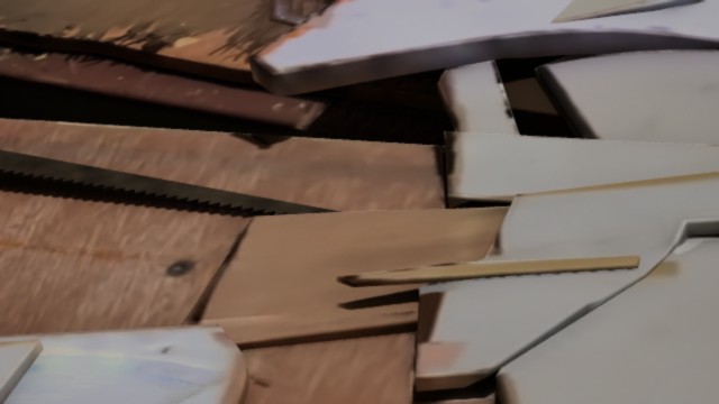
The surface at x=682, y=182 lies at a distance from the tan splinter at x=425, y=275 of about 81 millimetres.
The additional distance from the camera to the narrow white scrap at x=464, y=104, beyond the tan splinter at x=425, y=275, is 88 millimetres.
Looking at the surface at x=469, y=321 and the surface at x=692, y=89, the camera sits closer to the surface at x=469, y=321.
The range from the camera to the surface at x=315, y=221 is 602 millimetres.
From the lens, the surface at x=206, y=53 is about 750 millimetres away.
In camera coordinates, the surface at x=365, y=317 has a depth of 557 millimetres.
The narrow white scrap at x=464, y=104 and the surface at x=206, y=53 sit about 145 millimetres from each other.
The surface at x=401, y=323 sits 552 millimetres from the camera.
